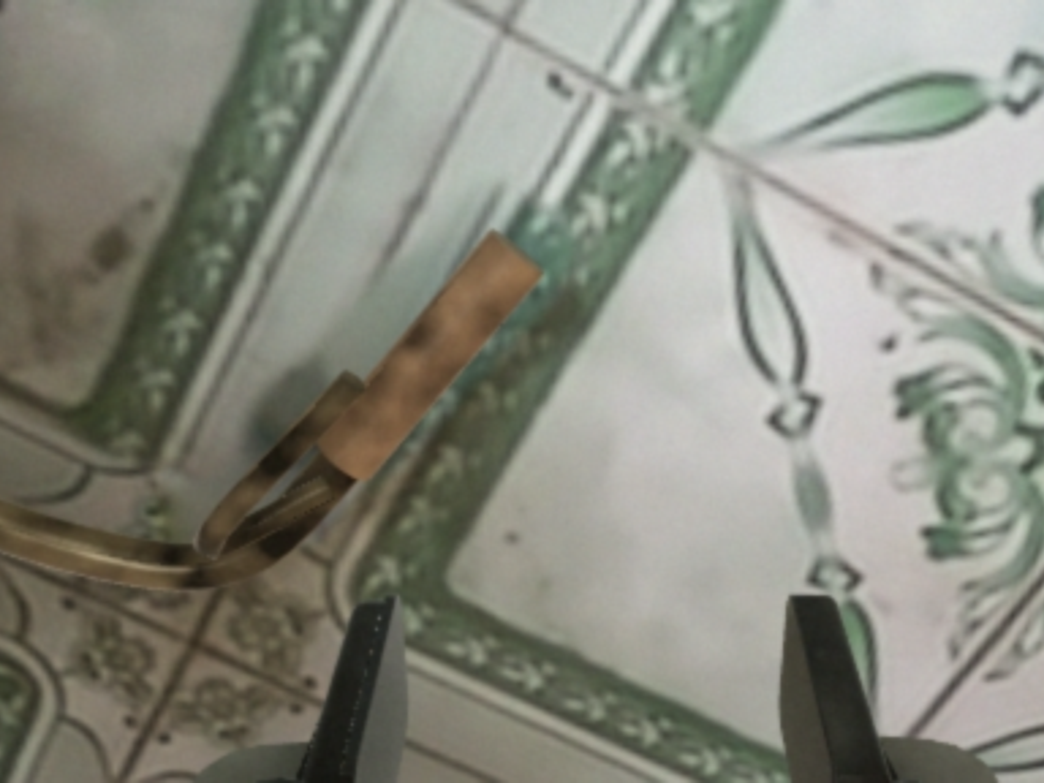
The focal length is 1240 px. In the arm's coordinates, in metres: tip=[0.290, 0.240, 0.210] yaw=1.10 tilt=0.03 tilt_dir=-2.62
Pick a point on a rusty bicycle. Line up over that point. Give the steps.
Rusty bicycle: pixel (409, 381)
Where the gripper would land: (613, 160)
Error right in the picture ~ -0.073 m
Error up in the picture ~ -0.074 m
Picture right, in the arm's axes = (cos(yaw), sin(yaw)) = (cos(1.10), sin(1.10)) = (0.454, 0.891)
Picture up, in the arm's axes = (-sin(yaw), cos(yaw)) = (-0.891, 0.454)
Move = error right * picture right + error up * picture up = -0.073 * (0.454, 0.891) + (-0.074) * (-0.891, 0.454) = (0.033, -0.099) m
Goal = tip + move = (0.290, 0.240) + (0.033, -0.099) = (0.323, 0.141) m
Distance to move = sqrt(0.033**2 + (-0.099)**2) = 0.104 m
Already lined up (within 0.02 m)? 0.104 >= 0.02, so no
